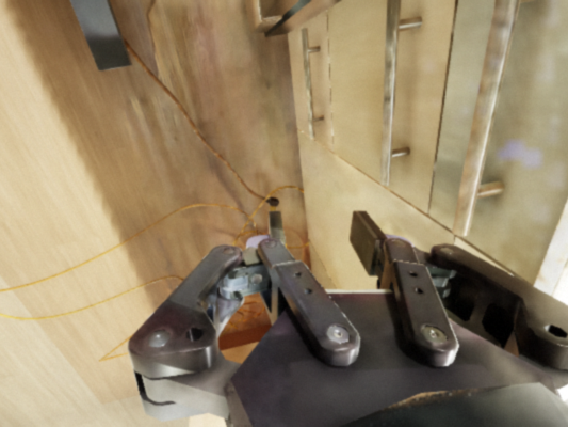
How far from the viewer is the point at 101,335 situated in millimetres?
1158

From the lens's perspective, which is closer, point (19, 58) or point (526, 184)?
point (526, 184)

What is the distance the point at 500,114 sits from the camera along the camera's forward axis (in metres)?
0.217

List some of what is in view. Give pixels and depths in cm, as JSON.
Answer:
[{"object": "drawer", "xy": [376, 116], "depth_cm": 38.6}]

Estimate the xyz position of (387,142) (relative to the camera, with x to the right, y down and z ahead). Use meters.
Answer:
(0.116, -0.081, 0.319)

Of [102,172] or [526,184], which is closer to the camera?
[526,184]

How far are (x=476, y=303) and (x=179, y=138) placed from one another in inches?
35.97

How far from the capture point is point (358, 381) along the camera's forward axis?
68 millimetres

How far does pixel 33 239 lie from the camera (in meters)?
0.912

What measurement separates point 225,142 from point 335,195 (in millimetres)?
467

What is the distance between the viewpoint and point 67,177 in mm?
850

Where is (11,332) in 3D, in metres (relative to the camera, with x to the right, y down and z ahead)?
(-1.120, 0.486, 1.055)

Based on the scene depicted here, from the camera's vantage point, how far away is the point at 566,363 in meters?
0.080

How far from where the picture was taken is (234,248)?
118 millimetres

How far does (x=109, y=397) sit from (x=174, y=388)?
1.768 m

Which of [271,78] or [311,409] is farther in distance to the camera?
[271,78]

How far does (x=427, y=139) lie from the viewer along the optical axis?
298 mm

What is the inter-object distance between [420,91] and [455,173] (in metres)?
0.094
